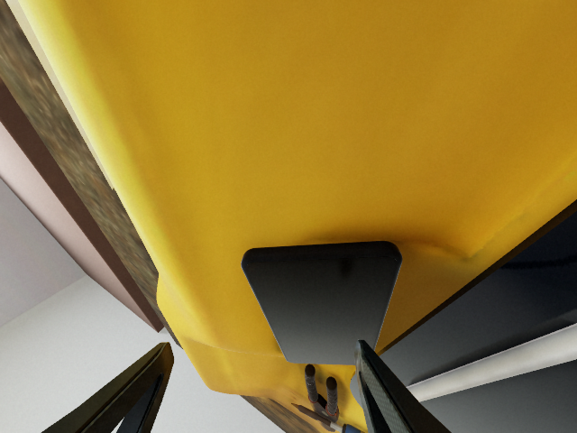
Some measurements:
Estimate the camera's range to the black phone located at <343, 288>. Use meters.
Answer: Roughly 0.106 m.
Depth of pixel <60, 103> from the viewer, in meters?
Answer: Its depth is about 0.216 m.
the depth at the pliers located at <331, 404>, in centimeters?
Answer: 26.9 cm from the camera.
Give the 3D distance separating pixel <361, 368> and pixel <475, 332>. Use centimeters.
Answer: Close to 7.9 cm.
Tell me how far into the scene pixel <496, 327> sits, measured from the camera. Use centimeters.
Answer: That's 10.5 cm.
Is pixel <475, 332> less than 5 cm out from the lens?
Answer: No
